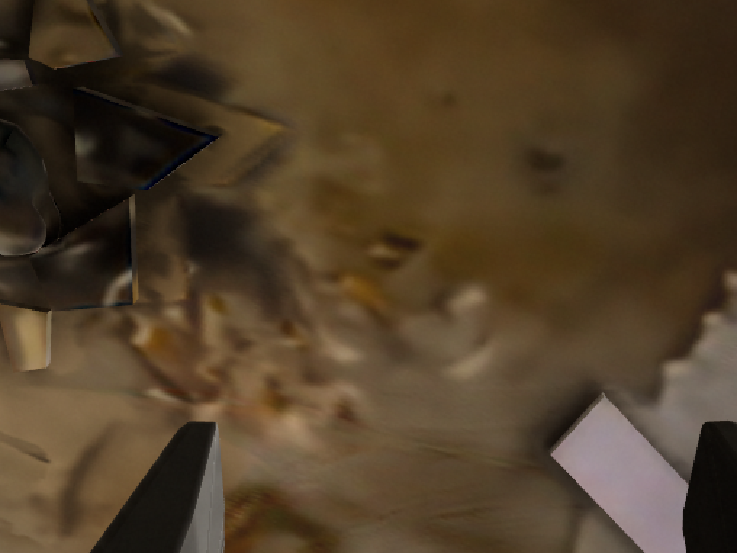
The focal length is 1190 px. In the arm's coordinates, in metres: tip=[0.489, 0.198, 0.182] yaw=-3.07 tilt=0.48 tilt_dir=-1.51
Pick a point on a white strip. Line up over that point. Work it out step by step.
White strip: pixel (647, 508)
Spot straight below the gripper: (389, 229)
Error right in the picture ≈ 0.059 m
Error up in the picture ≈ -0.063 m
Picture right, in the arm's axes = (cos(yaw), sin(yaw)) = (cos(-3.07), sin(-3.07)) = (-0.997, -0.072)
Picture up, in the arm's axes = (-sin(yaw), cos(yaw)) = (0.072, -0.997)
Move = error right × picture right + error up × picture up = 0.059 × (-0.997, -0.072) + (-0.063) × (0.072, -0.997) = (-0.063, 0.059) m
Target = tip + move = (0.489, 0.198) + (-0.063, 0.059) = (0.426, 0.257) m
Length of the move = √((-0.063)² + 0.059²) = 0.086 m
Lined up before the move (within 0.02 m)? 0.086 ≥ 0.02, so no
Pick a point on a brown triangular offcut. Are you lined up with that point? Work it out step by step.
Brown triangular offcut: pixel (61, 39)
Spot straight below the gripper: (389, 229)
Error right in the picture ≈ -0.071 m
Error up in the picture ≈ 0.042 m
Picture right, in the arm's axes = (cos(yaw), sin(yaw)) = (cos(-3.07), sin(-3.07)) = (-0.997, -0.072)
Picture up, in the arm's axes = (-sin(yaw), cos(yaw)) = (0.072, -0.997)
Move = error right × picture right + error up × picture up = -0.071 × (-0.997, -0.072) + 0.042 × (0.072, -0.997) = (0.074, -0.037) m
Target = tip + move = (0.489, 0.198) + (0.074, -0.037) = (0.563, 0.161) m
Length of the move = √(0.074² + (-0.037)²) = 0.083 m
Lined up (within 0.02 m)? 0.083 ≥ 0.02, so no
